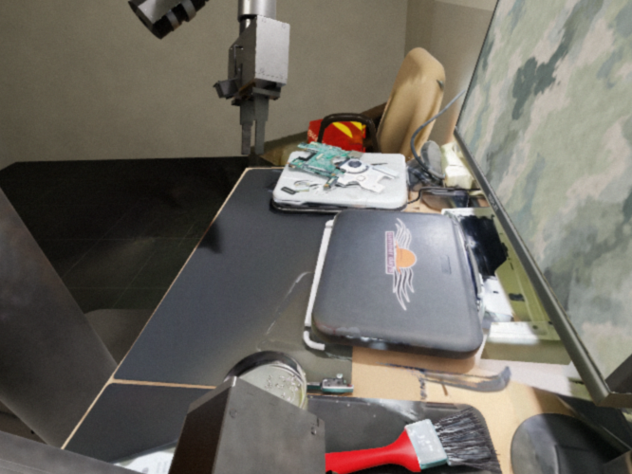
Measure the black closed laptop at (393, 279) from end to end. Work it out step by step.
Actual size ≈ 21.1 cm
Edge pixels: (321, 270), (484, 291)
Size in the image = sqrt((484 - 321)^2 + (291 - 270)^2) = 164 px
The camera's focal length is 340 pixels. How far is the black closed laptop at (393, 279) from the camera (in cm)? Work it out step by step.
Depth = focal length * actual size / size in the image = 340 * 21.1 / 164 = 43.7 cm
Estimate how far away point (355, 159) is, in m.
0.732
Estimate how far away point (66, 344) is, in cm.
57.6
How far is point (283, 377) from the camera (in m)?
0.379
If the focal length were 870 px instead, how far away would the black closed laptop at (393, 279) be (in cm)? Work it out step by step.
Depth = focal length * actual size / size in the image = 870 * 21.1 / 164 = 111.9 cm
